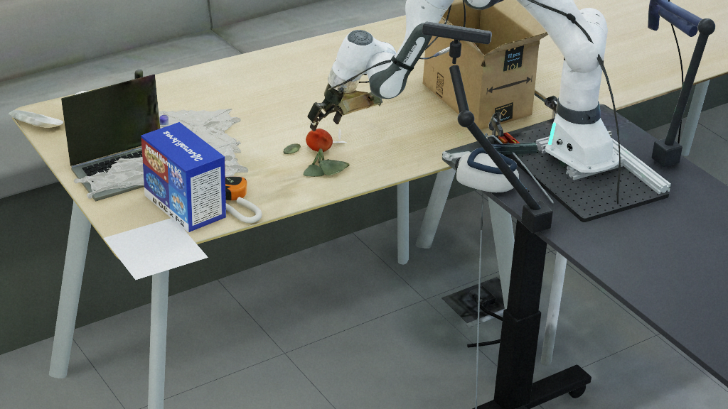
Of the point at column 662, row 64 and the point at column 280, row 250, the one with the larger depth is the point at column 280, row 250.
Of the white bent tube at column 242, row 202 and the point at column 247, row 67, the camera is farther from the point at column 247, row 67.
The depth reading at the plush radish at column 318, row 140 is 424cm.
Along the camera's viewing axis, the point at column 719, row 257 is 375cm out.
